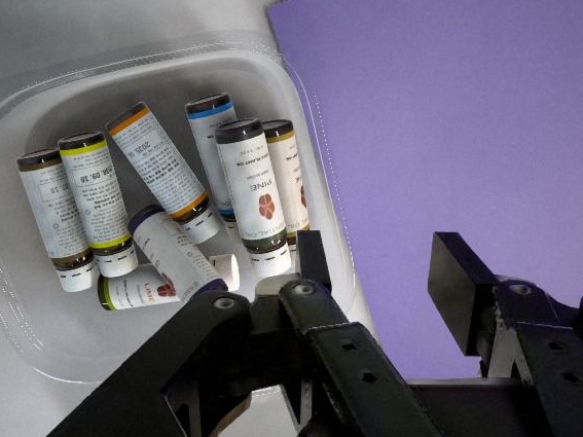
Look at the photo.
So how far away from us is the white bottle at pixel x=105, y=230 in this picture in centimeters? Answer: 28.3 centimetres
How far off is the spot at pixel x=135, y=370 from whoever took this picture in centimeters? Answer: 9.5 centimetres
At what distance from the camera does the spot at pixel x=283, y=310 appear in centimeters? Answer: 12.0 centimetres
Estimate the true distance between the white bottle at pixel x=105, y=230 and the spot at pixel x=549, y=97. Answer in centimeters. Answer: 24.6 centimetres
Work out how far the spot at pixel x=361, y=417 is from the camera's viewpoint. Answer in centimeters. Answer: 7.9 centimetres
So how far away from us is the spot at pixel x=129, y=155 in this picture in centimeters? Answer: 27.1 centimetres
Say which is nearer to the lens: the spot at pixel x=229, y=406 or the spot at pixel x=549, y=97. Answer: the spot at pixel x=229, y=406
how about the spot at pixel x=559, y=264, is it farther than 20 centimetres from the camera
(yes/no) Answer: yes
